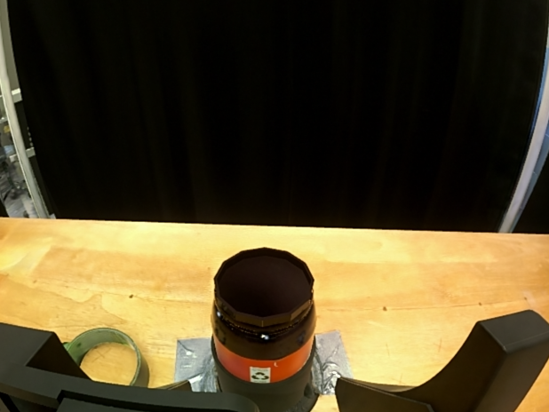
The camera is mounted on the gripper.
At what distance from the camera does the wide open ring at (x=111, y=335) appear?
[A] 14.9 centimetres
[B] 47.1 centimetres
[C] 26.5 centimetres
C
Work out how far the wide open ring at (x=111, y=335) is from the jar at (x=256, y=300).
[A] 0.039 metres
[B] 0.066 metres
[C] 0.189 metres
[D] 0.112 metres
C
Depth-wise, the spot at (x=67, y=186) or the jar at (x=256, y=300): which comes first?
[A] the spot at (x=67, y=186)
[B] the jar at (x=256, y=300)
B
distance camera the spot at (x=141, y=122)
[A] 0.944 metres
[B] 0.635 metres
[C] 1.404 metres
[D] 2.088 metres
B
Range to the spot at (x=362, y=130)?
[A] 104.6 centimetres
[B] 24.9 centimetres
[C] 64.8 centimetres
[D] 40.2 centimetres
C
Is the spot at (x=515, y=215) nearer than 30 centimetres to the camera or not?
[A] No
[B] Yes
A
